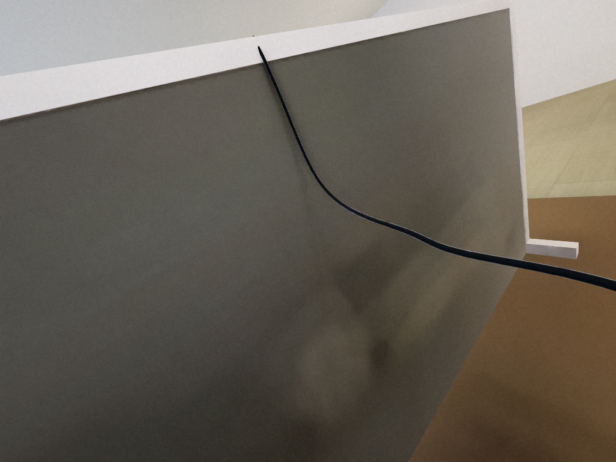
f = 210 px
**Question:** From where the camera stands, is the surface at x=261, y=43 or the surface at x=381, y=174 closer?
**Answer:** the surface at x=261, y=43

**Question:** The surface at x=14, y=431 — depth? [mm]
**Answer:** 193 mm

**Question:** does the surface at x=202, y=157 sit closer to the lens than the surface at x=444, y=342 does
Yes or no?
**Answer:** yes

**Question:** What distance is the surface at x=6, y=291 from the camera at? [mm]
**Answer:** 184 mm

